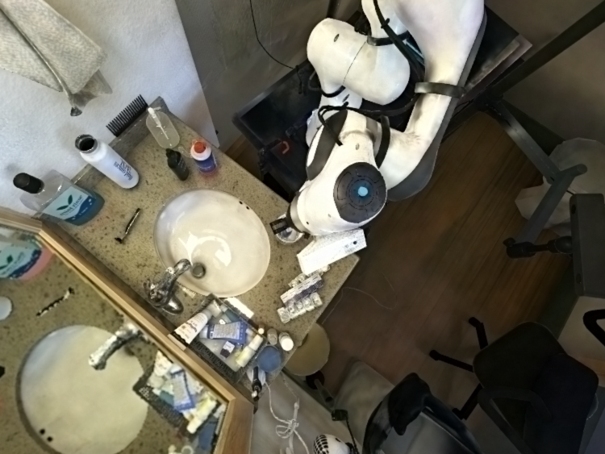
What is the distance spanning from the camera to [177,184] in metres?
0.934

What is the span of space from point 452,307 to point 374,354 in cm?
60.6

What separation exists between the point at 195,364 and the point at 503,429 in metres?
1.283

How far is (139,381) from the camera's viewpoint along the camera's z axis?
0.484 m

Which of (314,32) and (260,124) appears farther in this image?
(260,124)

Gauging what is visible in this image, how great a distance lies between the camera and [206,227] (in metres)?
1.046

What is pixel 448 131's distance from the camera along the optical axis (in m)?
0.915

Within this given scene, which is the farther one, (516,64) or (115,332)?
(516,64)

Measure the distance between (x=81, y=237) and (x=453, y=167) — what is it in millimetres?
2299

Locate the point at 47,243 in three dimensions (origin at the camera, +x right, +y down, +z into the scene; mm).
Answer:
(-715, 47, 698)

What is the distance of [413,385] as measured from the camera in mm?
1129

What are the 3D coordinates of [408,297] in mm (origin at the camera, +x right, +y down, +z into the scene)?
(672, 472, 1893)

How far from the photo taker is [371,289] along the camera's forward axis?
1868 mm

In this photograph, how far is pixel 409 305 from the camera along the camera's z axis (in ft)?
6.178

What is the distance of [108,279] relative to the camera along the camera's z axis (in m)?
0.758

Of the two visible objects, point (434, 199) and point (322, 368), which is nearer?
point (322, 368)

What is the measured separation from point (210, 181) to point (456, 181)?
6.096ft
